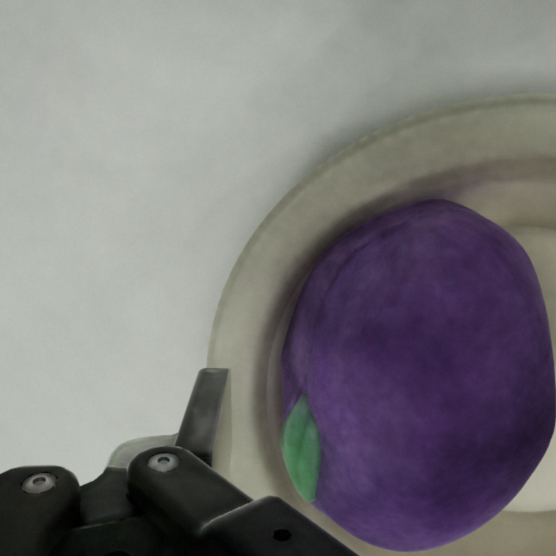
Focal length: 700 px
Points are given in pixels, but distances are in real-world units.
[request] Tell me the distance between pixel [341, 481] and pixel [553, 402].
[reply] About 50mm
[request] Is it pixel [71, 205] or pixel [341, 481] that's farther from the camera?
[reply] Pixel [71, 205]
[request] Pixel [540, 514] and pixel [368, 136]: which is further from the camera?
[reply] Pixel [540, 514]
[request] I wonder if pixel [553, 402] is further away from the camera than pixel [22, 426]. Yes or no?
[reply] No
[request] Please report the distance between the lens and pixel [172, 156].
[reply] About 216mm
